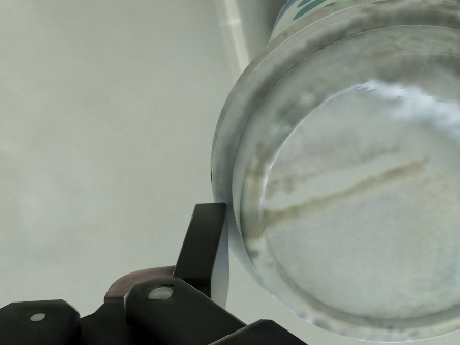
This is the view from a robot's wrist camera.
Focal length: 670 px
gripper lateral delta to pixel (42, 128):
left by 5.1 inches
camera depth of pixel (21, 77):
10.7 inches
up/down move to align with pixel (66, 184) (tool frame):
down by 1.6 inches
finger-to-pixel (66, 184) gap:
7.2 inches
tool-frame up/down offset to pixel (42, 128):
down by 0.6 inches
